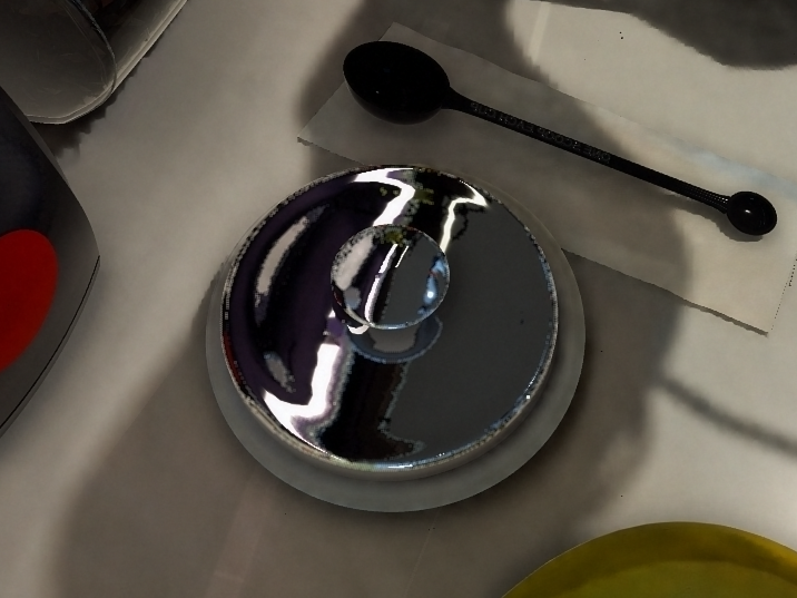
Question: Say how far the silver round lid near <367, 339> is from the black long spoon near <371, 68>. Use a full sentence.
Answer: The actual distance between the silver round lid near <367, 339> and the black long spoon near <371, 68> is close to 0.149 meters.

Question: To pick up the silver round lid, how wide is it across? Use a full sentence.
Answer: The real width of the silver round lid is about 0.127 meters.

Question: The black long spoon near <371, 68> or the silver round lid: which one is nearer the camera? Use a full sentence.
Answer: Weighing the black long spoon near <371, 68> against the silver round lid for camera distance, the nearer is the silver round lid.

